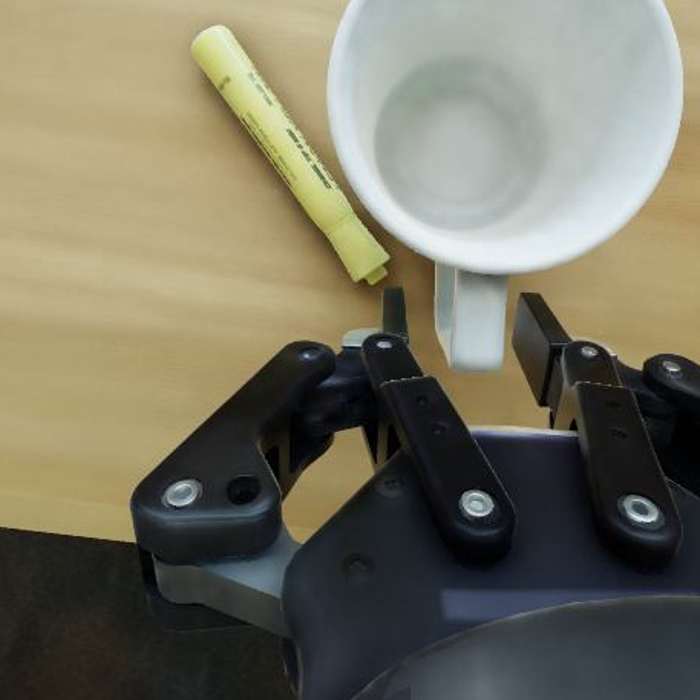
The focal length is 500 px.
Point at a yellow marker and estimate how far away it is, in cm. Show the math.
Location: (320, 199)
Edges: (203, 32), (339, 221)
Size in the image = sqrt((339 - 203)^2 + (221 - 32)^2) = 233 px
True size: about 9.1 cm
Depth = focal length * true size / size in the image = 500 * 9.1 / 233 = 19.5 cm
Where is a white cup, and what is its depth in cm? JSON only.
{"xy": [461, 137], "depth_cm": 21.6}
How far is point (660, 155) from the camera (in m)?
0.135
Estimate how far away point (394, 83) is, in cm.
19.8
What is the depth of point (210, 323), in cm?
22.6
